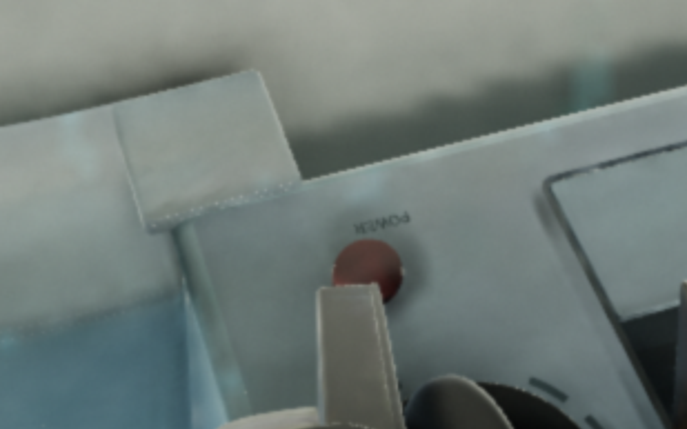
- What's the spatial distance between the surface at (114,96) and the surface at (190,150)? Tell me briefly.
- approx 2.3 centimeters
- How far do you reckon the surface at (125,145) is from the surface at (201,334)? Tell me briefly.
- They're about 3.5 centimeters apart.
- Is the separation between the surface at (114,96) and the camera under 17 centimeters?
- nope
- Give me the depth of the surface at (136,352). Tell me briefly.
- Around 23.1 centimeters.
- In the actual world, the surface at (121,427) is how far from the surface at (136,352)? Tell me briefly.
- Roughly 2.6 centimeters in a straight line.
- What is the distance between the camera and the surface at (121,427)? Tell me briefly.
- It's roughly 25.1 centimeters from the lens.
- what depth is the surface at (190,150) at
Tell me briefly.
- The camera is 23.0 centimeters from the surface at (190,150).
